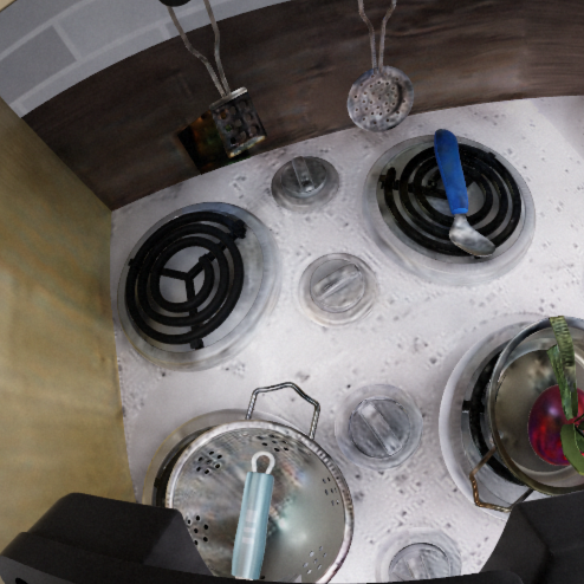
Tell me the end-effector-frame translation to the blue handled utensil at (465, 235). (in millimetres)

80 to the right, 131 up, 149 forward

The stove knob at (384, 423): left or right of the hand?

right

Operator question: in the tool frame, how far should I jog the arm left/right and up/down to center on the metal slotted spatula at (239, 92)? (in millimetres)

64 to the left, 220 up

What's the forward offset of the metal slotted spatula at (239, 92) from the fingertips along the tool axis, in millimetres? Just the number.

123

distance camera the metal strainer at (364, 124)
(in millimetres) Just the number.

230

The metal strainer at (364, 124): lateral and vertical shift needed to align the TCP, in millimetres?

13 to the right, 204 up

